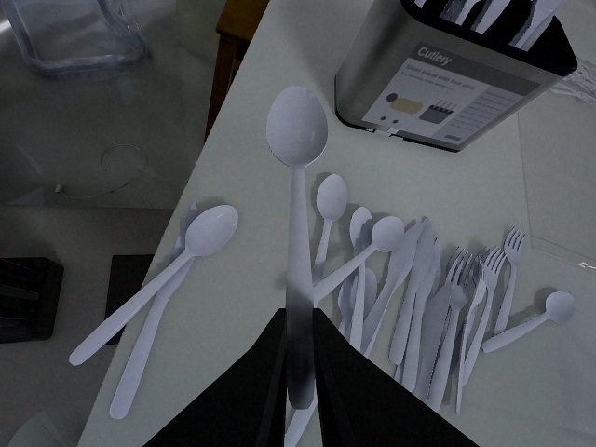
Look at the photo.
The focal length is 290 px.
1. Next: depth of the white plastic fork near column 490, row 292 minus depth of the white plastic spoon near column 292, row 128. (in cm)
13.4 centimetres
2. Next: depth of the white plastic knife near column 436, row 326 minus depth of point column 135, row 390. (in cm)
7.3 centimetres
3. Next: depth of point column 80, row 294 minus depth of point column 444, row 319. (in cm)
38.1 centimetres
4. Is it point column 428, row 222 or point column 38, row 326 that's farther from the camera?
Point column 38, row 326
5. Order point column 503, row 115 and point column 299, row 360 by distance to the camera: which is closest?
Point column 299, row 360
6. Compute the norm of the vector from point column 80, row 294 to the white plastic spoon near column 292, row 128. (in cm)
71.8 centimetres
